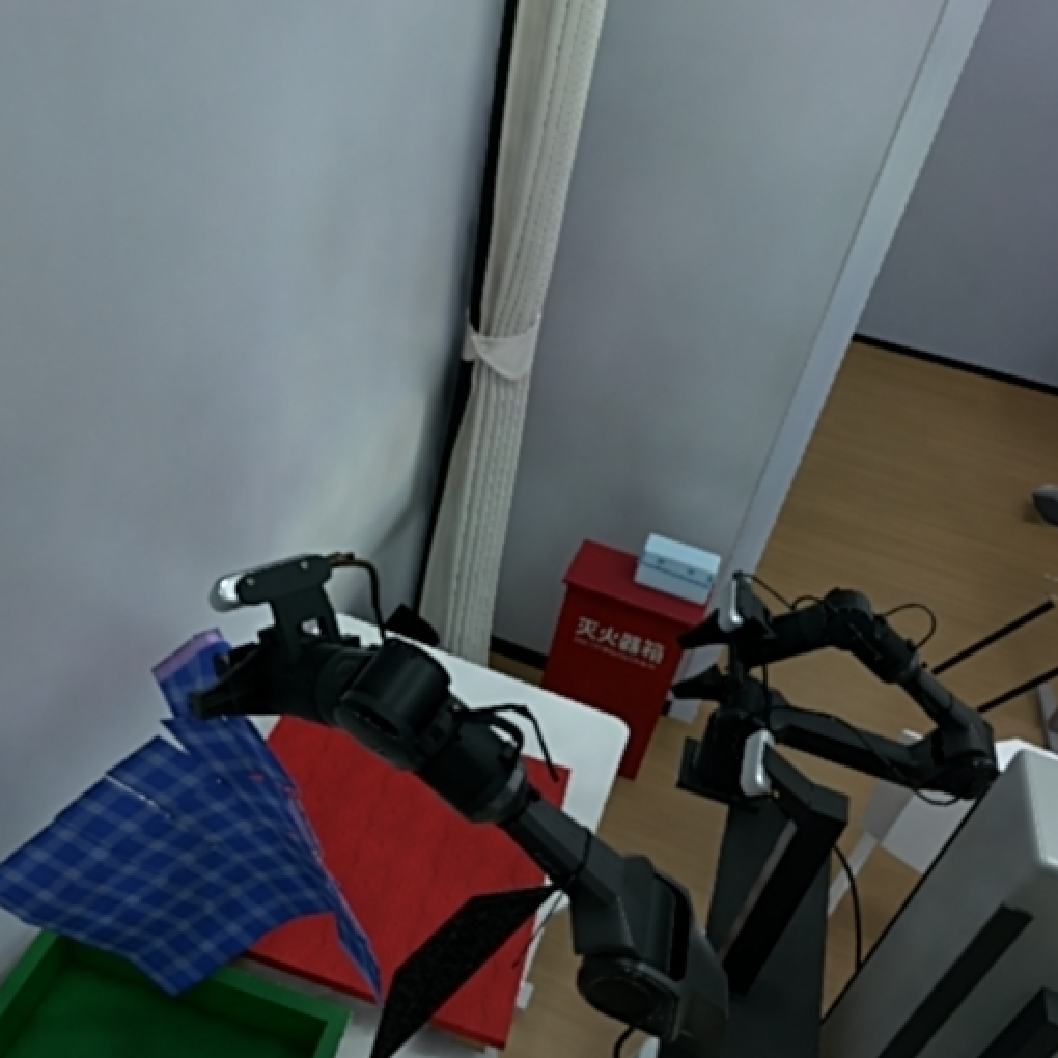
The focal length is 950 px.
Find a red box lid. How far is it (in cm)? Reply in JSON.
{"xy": [592, 575], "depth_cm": 233.8}
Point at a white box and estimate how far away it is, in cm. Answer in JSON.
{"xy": [662, 552], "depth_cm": 228.0}
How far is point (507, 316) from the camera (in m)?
1.962
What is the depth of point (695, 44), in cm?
193.6
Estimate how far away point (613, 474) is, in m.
2.490
